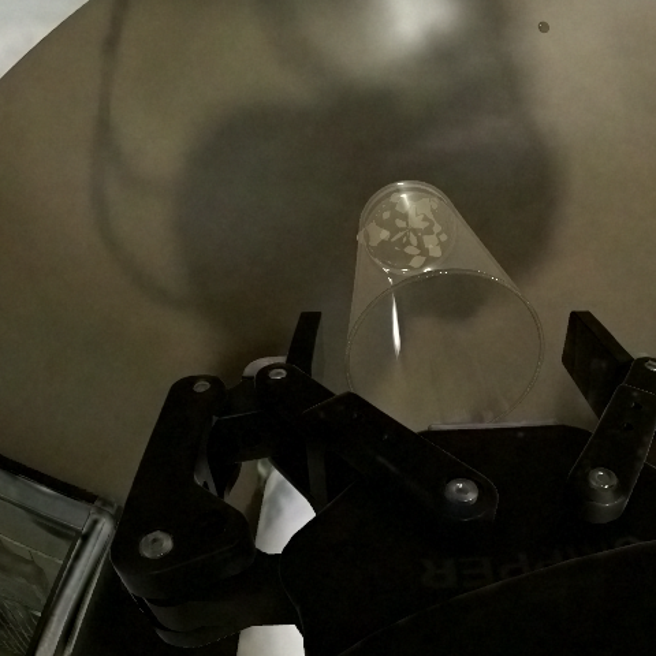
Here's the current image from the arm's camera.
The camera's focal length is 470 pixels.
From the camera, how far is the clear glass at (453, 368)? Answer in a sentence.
Measured from the camera, the clear glass at (453, 368) is 21.5 centimetres away.
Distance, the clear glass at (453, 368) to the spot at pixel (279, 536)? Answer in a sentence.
Between the clear glass at (453, 368) and the spot at pixel (279, 536), the distance is 18.0 centimetres.
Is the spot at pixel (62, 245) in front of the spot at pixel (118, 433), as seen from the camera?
Yes
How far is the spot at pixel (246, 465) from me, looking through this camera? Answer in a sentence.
Seen from the camera, the spot at pixel (246, 465) lies at a depth of 42.1 centimetres.
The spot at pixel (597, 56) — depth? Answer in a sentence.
From where the picture was taken, the spot at pixel (597, 56) is about 23.0 centimetres away.
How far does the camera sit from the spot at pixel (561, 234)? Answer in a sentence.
The spot at pixel (561, 234) has a depth from the camera of 29.4 centimetres.
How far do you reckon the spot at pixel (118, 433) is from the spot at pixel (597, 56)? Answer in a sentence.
The spot at pixel (597, 56) lies at a distance from the spot at pixel (118, 433) of about 49.3 centimetres.
